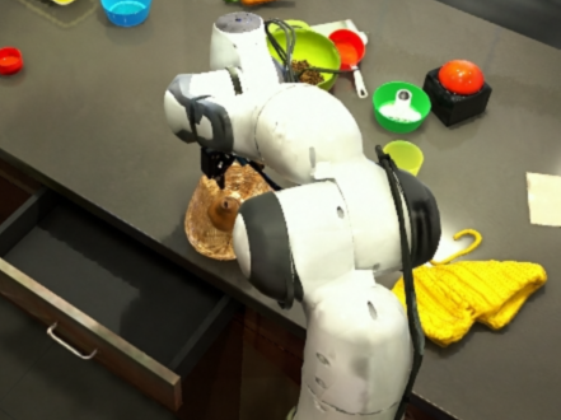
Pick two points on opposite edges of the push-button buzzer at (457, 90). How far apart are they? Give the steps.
Real span ≈ 13.0 cm
Endpoints: (446, 63), (468, 118)
Span in pixels = √((468 − 446)² + (118 − 63)²) = 59 px
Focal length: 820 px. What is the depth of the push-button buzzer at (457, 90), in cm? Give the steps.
Distance from the camera = focal length × real span / span in pixels = 820 × 13.0 / 59 = 180.7 cm
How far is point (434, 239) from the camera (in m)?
0.832
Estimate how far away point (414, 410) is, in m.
1.411
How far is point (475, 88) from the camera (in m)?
1.677
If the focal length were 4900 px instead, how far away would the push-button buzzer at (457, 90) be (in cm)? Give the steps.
Distance from the camera = focal length × real span / span in pixels = 4900 × 13.0 / 59 = 1079.7 cm
